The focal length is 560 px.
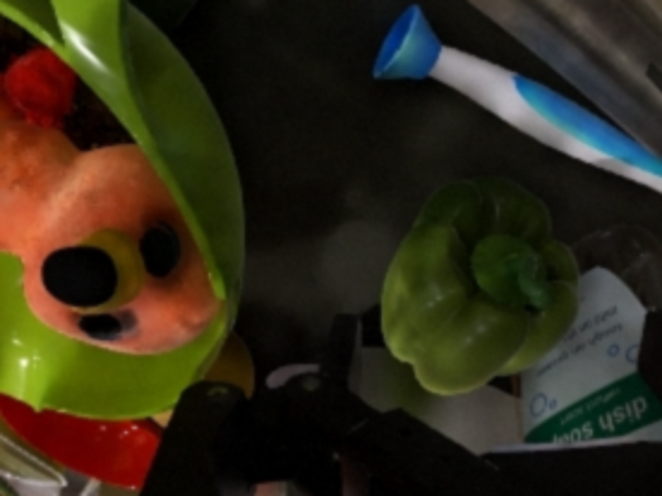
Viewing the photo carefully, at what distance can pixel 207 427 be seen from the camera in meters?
0.10

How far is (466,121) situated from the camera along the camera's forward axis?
20.9 centimetres

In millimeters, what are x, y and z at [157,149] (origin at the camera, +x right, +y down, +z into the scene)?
(-40, -22, 122)

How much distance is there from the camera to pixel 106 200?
16.4 cm

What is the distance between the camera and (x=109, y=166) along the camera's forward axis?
171 millimetres

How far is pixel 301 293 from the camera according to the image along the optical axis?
0.29 m

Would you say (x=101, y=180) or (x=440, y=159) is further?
(x=440, y=159)

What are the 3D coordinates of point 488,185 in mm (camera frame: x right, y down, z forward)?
(60, -23, 208)

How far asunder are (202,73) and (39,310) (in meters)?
0.11

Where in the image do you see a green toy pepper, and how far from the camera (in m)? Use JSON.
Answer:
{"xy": [454, 283], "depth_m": 0.185}

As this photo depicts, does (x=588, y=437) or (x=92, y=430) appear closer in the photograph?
(x=588, y=437)

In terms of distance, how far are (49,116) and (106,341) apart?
0.259 ft

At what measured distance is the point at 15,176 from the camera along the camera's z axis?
0.16 metres

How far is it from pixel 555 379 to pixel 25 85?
0.23 metres

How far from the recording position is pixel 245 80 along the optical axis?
0.677 ft

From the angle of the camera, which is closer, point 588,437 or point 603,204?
point 588,437

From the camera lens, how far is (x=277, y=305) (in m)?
0.30

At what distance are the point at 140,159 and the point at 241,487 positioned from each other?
4.45 inches
